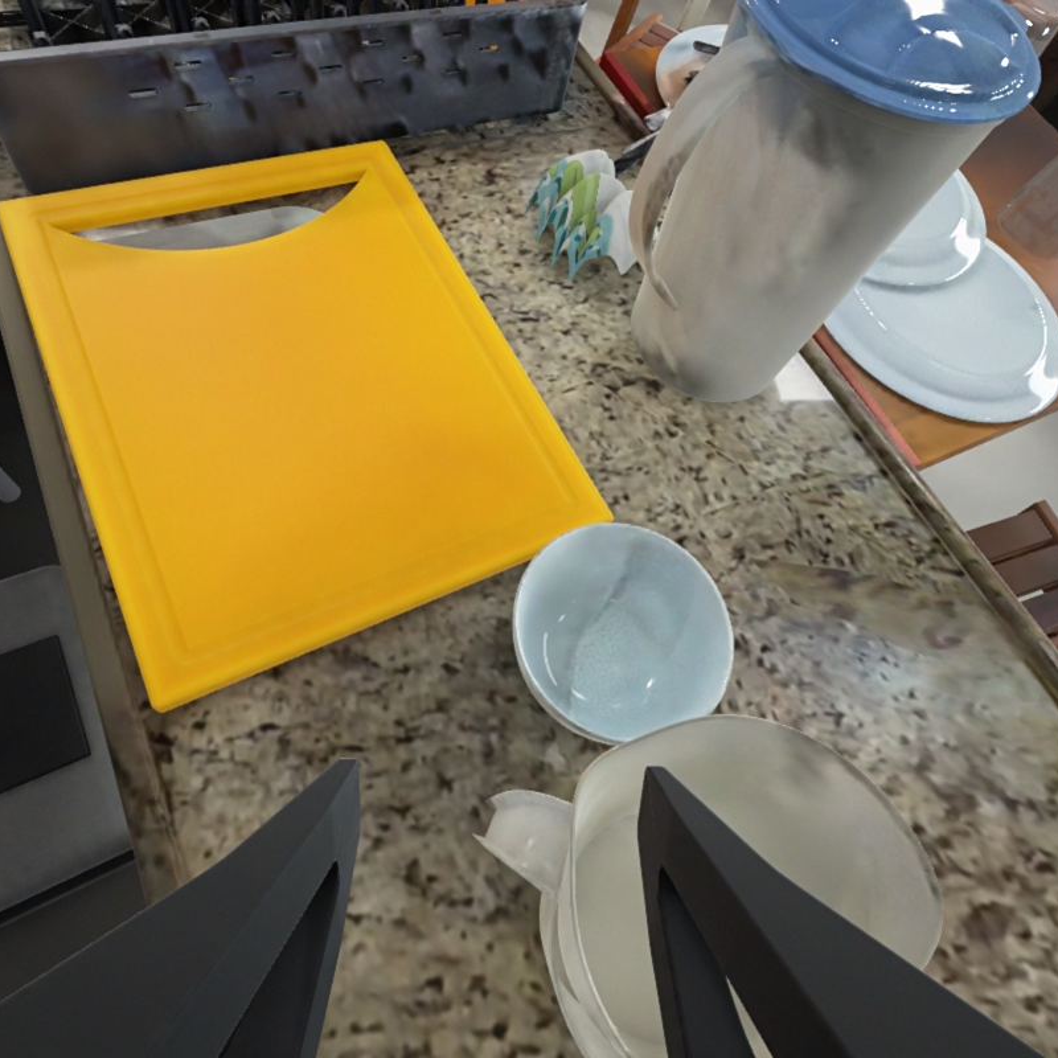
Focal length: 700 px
Which one is closer up, the white plate at (983, 373) or the yellow cutting board at (236, 392)?
yellow cutting board

width check, the yellow cutting board at (236, 392) vs 28 inches: is it wider
(Y/N)
N.

